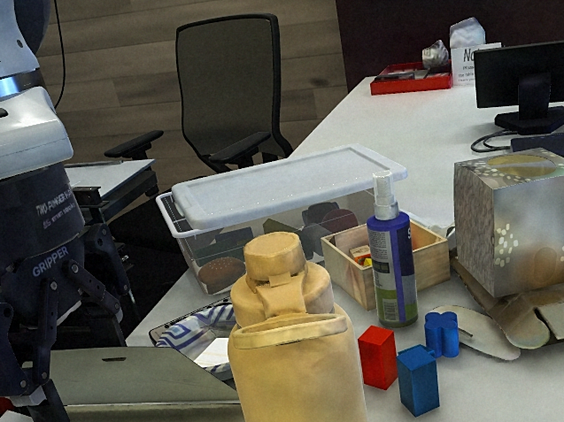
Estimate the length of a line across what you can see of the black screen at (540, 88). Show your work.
Real size ≈ 19.1 cm
Edge pixels: (535, 43), (546, 134)
Apparent size = √((546 − 535)² + (134 − 43)²) = 92 px
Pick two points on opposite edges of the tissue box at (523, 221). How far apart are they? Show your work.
Real size ≈ 16.7 cm
Edge pixels: (518, 151), (529, 290)
Apparent size = √((529 − 518)² + (290 − 151)²) = 139 px
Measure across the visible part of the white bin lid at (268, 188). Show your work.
Real size ≈ 33.9 cm
Edge pixels: (177, 209), (392, 160)
Apparent size = √((392 − 177)² + (209 − 160)²) = 221 px
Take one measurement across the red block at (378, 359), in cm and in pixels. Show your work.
Real size ≈ 6.9 cm
Edge pixels: (374, 325), (382, 389)
Apparent size = √((382 − 374)² + (389 − 325)²) = 64 px
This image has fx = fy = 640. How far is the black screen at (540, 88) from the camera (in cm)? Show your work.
Distance from the camera = focal length × real size ÷ apparent size = 640 × 19.1 ÷ 92 = 132.9 cm
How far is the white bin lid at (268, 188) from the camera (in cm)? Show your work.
Distance from the camera = focal length × real size ÷ apparent size = 640 × 33.9 ÷ 221 = 98.2 cm
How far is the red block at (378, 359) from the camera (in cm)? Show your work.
Distance from the camera = focal length × real size ÷ apparent size = 640 × 6.9 ÷ 64 = 69.0 cm
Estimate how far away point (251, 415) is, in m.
0.44
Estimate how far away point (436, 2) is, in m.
2.10
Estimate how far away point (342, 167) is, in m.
1.01
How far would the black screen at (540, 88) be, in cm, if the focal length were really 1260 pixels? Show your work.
Distance from the camera = focal length × real size ÷ apparent size = 1260 × 19.1 ÷ 92 = 261.6 cm
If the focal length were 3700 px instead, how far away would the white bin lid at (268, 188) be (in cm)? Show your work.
Distance from the camera = focal length × real size ÷ apparent size = 3700 × 33.9 ÷ 221 = 567.6 cm
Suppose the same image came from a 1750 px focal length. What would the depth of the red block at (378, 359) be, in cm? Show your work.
Distance from the camera = focal length × real size ÷ apparent size = 1750 × 6.9 ÷ 64 = 188.7 cm
